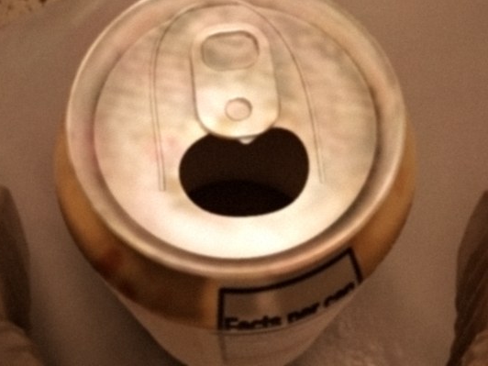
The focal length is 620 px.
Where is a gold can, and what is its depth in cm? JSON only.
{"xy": [263, 199], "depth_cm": 21.0}
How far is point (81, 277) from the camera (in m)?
0.210
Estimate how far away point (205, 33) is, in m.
0.109
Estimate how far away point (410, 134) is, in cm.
10.9
